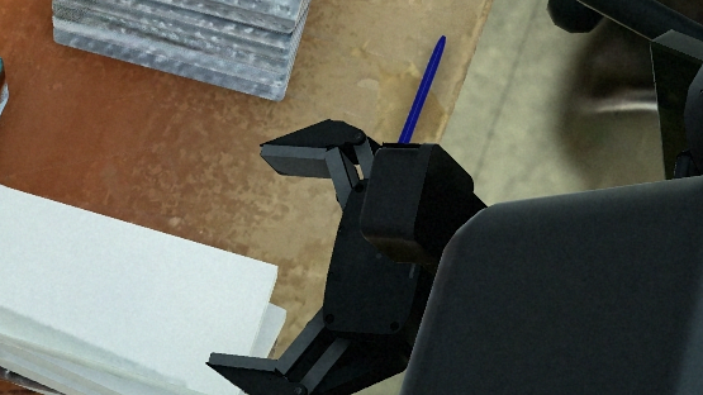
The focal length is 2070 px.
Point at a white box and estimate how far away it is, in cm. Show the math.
Position in the image: (205, 295)
Opposite edges: (78, 365), (120, 220)
Apparent span = sqrt((120 - 78)**2 + (365 - 220)**2) = 151 px
Real span ~ 8.6 cm
Distance = focal length * real span / apparent span = 2070 * 8.6 / 151 = 117.9 cm
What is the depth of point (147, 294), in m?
1.132
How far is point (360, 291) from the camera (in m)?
0.996
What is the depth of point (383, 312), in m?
0.987
